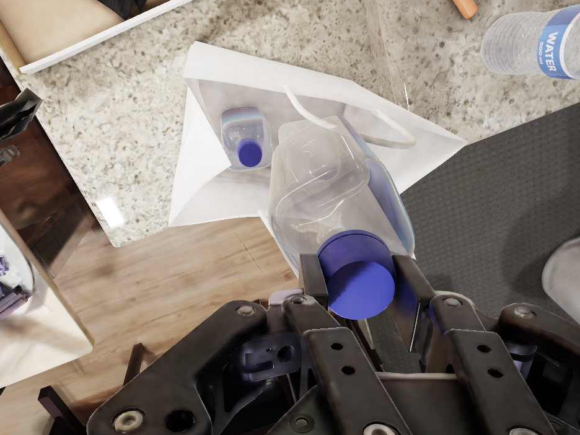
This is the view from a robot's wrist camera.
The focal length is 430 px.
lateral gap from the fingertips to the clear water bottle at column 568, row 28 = right 9.2 inches
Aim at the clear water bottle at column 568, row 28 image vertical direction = up
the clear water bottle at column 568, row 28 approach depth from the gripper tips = 11.5 inches
